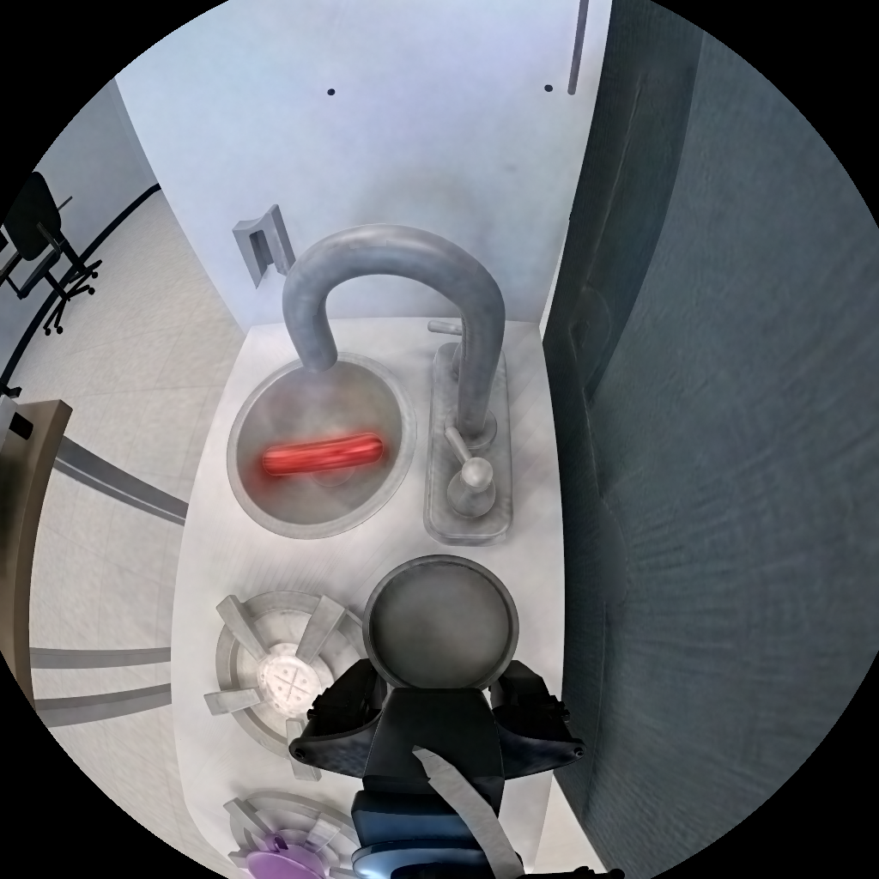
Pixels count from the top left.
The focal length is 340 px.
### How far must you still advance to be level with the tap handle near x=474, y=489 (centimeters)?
approximately 2.5cm

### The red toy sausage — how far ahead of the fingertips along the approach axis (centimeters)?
approximately 10.8cm

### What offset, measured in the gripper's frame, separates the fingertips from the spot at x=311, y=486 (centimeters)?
11.5cm to the left, 9.0cm up, 14.2cm forward

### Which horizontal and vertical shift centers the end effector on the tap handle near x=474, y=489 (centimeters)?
1.9cm to the right, 9.2cm up

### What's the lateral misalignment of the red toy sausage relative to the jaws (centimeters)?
7.6cm to the left

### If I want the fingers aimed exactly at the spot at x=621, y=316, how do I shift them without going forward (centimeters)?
14.4cm to the right, 22.1cm up

